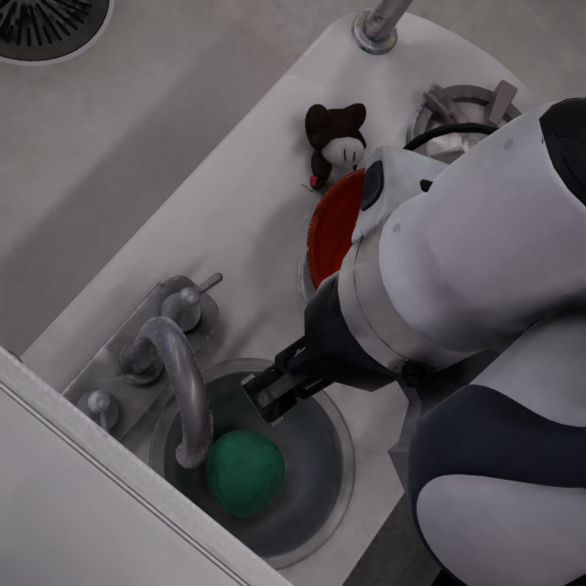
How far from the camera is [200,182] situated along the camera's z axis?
32.05 inches

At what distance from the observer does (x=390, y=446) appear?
79.4 centimetres

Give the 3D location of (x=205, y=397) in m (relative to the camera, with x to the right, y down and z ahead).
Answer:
(-0.054, 0.064, 0.598)

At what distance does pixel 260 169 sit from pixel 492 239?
43.8cm

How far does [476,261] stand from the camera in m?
0.43

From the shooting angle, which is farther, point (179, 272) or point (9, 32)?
point (9, 32)

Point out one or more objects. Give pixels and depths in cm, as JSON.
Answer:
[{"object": "plush toy", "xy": [330, 131], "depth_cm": 82.7}, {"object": "tap spout", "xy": [149, 338], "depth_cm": 62.5}, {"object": "tap knob", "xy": [189, 310], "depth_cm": 72.5}]

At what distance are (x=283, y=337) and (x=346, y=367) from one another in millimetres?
243

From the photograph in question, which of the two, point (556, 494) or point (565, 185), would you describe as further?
point (565, 185)

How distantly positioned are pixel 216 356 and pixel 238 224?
4.54 inches

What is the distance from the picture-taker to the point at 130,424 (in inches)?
28.40

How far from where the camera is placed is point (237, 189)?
2.695 feet

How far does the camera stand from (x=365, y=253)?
507mm

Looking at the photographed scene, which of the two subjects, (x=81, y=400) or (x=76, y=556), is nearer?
(x=76, y=556)

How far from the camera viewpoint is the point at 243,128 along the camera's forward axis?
0.84m

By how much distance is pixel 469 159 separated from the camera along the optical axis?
438 millimetres

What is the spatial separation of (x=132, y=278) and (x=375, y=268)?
32.7 centimetres

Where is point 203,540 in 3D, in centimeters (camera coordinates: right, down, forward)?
(-3.3, 9.1, 35.6)
